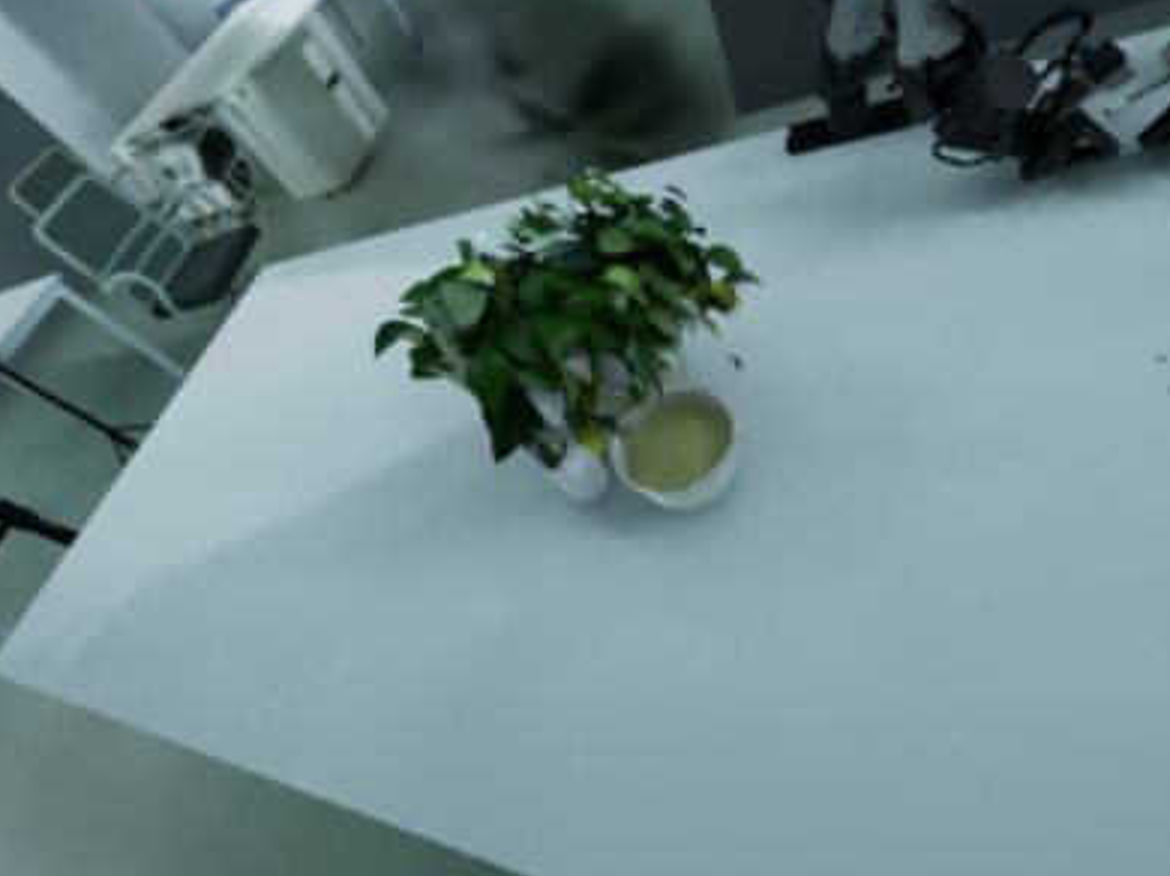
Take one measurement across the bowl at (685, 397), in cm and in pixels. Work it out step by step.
Actual span ≈ 16.5 cm
Edges: (675, 387), (675, 509)
Span in the image = 509 − 387 = 122 px
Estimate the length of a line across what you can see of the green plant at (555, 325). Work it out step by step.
Actual span ≈ 30.3 cm
Edges: (481, 410), (668, 198)
Span in the image = √((668 − 481)² + (410 − 198)²) = 283 px
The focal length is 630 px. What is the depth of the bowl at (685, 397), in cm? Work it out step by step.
Distance = focal length × actual span / span in the image = 630 × 16.5 / 122 = 85.2 cm
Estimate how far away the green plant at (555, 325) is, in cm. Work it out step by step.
Distance = focal length × actual span / span in the image = 630 × 30.3 / 283 = 67.5 cm
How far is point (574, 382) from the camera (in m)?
0.703
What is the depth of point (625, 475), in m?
0.801
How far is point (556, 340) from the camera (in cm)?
65.9
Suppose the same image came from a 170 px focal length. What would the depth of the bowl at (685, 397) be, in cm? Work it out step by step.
Distance = focal length × actual span / span in the image = 170 × 16.5 / 122 = 23.0 cm
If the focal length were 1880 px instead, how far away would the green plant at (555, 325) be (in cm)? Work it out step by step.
Distance = focal length × actual span / span in the image = 1880 × 30.3 / 283 = 201.3 cm
